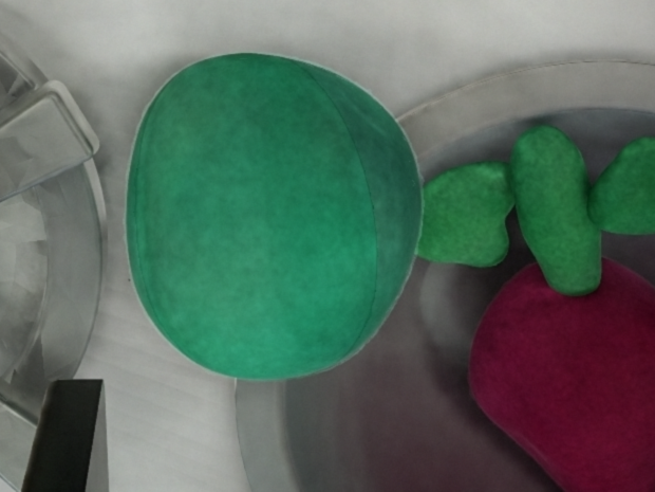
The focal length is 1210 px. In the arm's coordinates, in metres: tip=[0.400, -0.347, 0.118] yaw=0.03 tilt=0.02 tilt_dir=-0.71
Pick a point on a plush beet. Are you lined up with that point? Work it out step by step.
Plush beet: pixel (618, 424)
Going straight down, the gripper lands at: (348, 244)
Gap right in the image ~ 0.079 m
Gap up in the image ~ -0.071 m
Image right, in the arm's axes = (cos(yaw), sin(yaw)) = (cos(0.03), sin(0.03)) = (1.000, 0.030)
Image up, in the arm's axes = (-sin(yaw), cos(yaw)) = (-0.030, 1.000)
Move = gap right * image right + gap up * image up = 0.079 * (1.000, 0.030) + (-0.071) * (-0.030, 1.000) = (0.081, -0.069) m
Goal = tip + move = (0.400, -0.347) + (0.081, -0.069) = (0.481, -0.416) m
Distance to move = sqrt(0.081**2 + (-0.069)**2) = 0.106 m
Lined up (within 0.02 m)? 0.106 >= 0.02, so no
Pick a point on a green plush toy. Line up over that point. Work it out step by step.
Green plush toy: pixel (225, 256)
Going straight down, the gripper lands at: (348, 244)
Gap right in the image ~ -0.023 m
Gap up in the image ~ -0.003 m
Image right, in the arm's axes = (cos(yaw), sin(yaw)) = (cos(0.03), sin(0.03)) = (1.000, 0.030)
Image up, in the arm's axes = (-sin(yaw), cos(yaw)) = (-0.030, 1.000)
Move = gap right * image right + gap up * image up = -0.023 * (1.000, 0.030) + (-0.003) * (-0.030, 1.000) = (-0.023, -0.004) m
Goal = tip + move = (0.400, -0.347) + (-0.023, -0.004) = (0.377, -0.351) m
Distance to move = sqrt((-0.023)**2 + (-0.004)**2) = 0.023 m
Lined up to begin with (within 0.02 m)? 0.023 >= 0.02, so no
